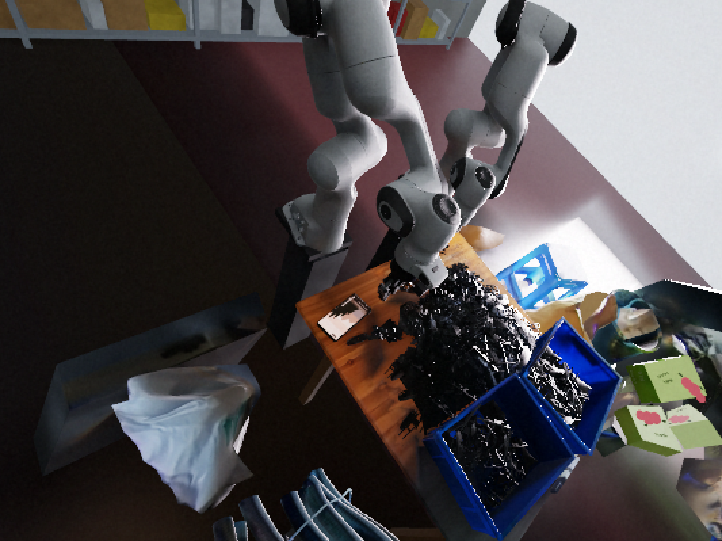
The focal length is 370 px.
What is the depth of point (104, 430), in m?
1.200
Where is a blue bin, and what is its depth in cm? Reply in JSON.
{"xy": [516, 403], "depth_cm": 111.2}
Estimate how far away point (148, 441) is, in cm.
86.1
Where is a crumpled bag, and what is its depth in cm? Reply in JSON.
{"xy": [194, 407], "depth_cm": 94.9}
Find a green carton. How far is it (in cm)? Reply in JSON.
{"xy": [694, 434], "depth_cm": 159.3}
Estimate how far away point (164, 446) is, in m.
0.875
